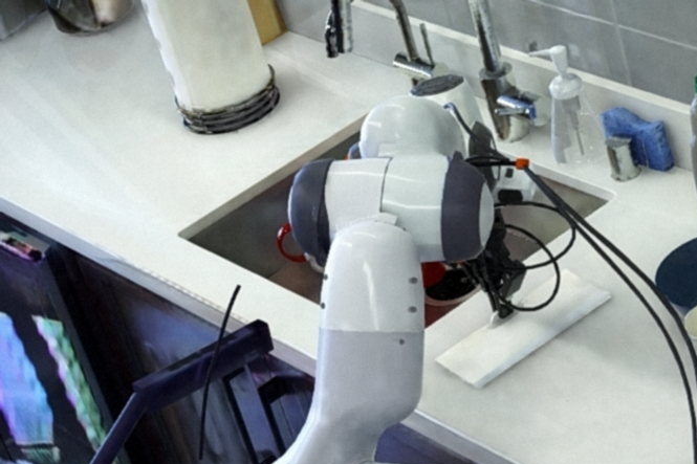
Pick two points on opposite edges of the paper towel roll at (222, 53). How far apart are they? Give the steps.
Physical span ~ 15.7 cm
Edge pixels: (167, 72), (260, 42)
Span in the image = sqrt((260 - 167)**2 + (72 - 42)**2) = 98 px
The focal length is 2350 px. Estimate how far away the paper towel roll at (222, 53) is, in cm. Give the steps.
Depth = focal length * physical span / span in the image = 2350 * 15.7 / 98 = 376.5 cm
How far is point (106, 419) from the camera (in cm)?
389.3
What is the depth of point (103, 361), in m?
3.86
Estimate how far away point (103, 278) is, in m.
3.70
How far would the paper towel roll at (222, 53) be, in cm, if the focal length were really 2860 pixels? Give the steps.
Depth = focal length * physical span / span in the image = 2860 * 15.7 / 98 = 458.2 cm
